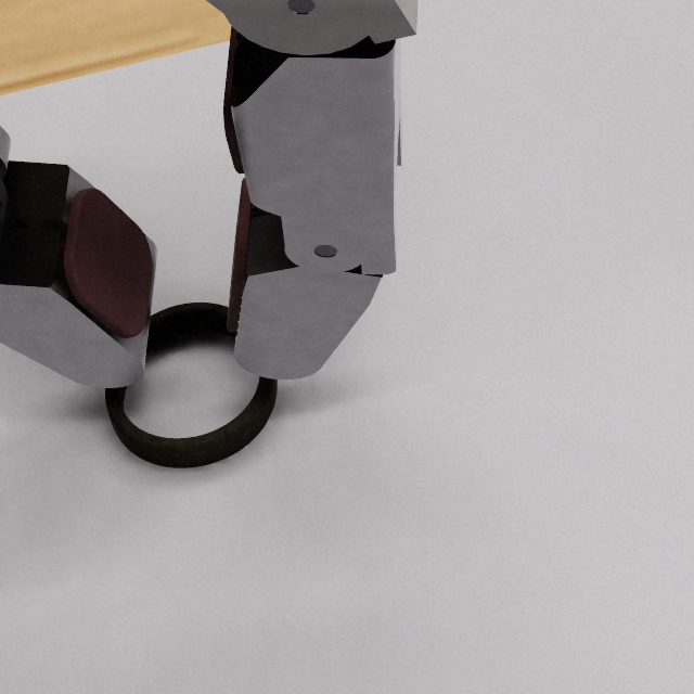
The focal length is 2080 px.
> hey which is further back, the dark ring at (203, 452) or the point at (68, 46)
the point at (68, 46)
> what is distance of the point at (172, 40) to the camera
~63.7 cm
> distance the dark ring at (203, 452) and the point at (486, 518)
~7.0 cm
